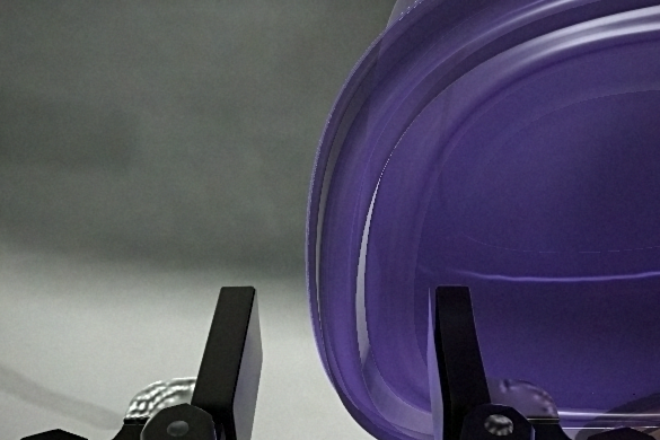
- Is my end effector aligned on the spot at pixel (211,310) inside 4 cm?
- No.
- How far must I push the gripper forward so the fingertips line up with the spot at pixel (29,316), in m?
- 0.081 m.
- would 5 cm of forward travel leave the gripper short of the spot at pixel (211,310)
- Yes.
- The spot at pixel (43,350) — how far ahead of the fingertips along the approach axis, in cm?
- 8.7 cm.
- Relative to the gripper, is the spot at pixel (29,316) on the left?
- Yes.
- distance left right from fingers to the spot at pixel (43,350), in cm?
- 11.5 cm left.
